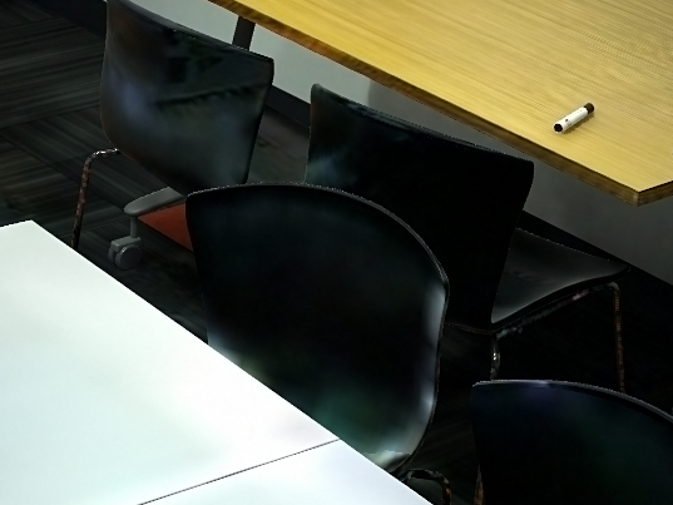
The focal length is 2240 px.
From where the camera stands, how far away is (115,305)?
314.1cm

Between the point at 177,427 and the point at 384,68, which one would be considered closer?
the point at 177,427

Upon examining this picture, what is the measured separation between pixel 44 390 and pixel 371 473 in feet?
1.484

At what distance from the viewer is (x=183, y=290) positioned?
484.1 centimetres

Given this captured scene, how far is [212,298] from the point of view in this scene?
11.377 ft

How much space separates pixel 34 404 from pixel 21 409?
0.067 ft

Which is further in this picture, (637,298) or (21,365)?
(637,298)

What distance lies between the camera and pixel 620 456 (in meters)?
2.831

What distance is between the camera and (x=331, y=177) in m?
3.806

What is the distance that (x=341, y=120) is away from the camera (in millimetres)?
3725

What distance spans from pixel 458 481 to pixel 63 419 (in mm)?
1482

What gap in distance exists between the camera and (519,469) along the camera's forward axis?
293.0 cm

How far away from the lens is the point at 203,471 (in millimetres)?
2749

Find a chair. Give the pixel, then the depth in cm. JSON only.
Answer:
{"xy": [466, 189], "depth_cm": 362.1}

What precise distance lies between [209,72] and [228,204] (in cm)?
64.3

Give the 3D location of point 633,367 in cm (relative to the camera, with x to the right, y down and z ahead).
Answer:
(61.6, 23.9, 464.6)

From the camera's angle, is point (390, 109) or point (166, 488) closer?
point (166, 488)

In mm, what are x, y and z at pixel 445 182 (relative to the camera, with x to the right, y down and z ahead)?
(177, -114, 3631)
